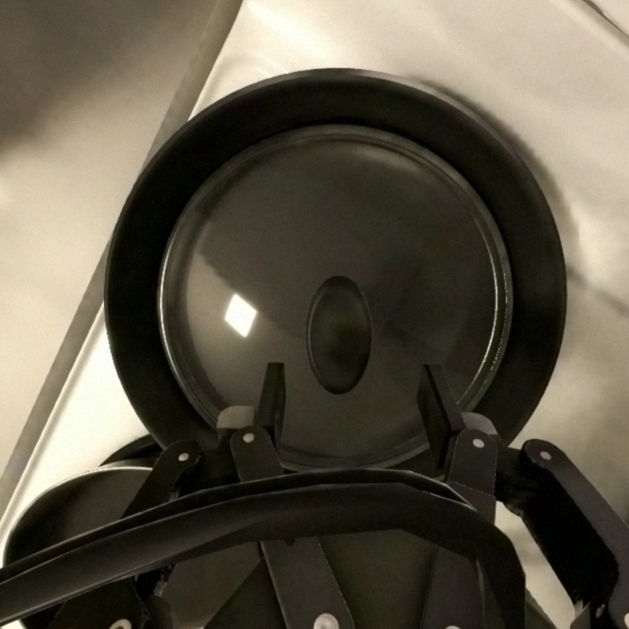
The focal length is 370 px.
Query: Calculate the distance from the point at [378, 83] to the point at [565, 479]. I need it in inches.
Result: 8 inches.
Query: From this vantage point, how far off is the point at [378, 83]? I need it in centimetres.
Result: 20 centimetres.
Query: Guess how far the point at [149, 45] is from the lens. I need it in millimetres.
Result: 240 millimetres.
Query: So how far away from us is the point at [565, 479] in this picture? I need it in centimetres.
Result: 10 centimetres.
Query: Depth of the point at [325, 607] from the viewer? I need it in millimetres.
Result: 72 millimetres.
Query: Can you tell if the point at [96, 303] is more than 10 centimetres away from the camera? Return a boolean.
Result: True
